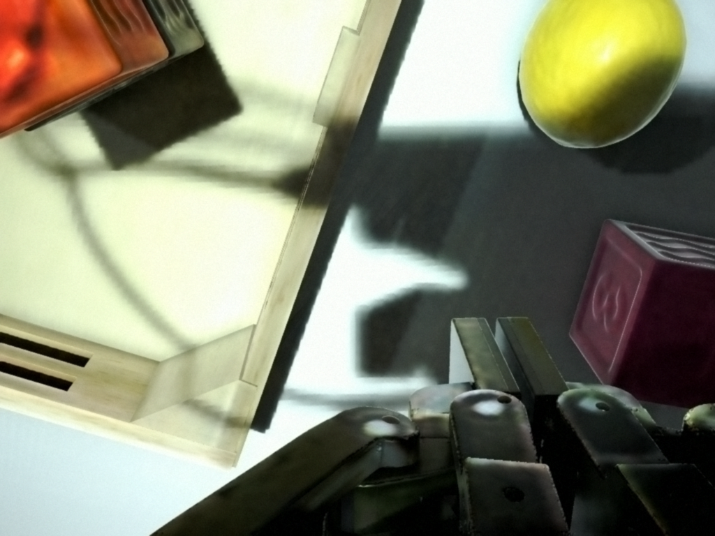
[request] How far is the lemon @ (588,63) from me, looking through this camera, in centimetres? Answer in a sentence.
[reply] The range from the camera to the lemon @ (588,63) is 23.4cm.
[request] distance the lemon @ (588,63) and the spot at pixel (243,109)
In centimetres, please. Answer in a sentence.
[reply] The segment joining the lemon @ (588,63) and the spot at pixel (243,109) has a length of 12.4cm.
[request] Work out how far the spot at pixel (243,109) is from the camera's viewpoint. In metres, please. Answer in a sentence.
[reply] Relative to the camera, the spot at pixel (243,109) sits at a depth of 0.283m.
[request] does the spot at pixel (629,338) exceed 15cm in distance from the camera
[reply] yes
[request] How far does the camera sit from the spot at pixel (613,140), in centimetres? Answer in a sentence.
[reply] The depth of the spot at pixel (613,140) is 25.4cm.
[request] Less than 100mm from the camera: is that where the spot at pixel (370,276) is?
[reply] no
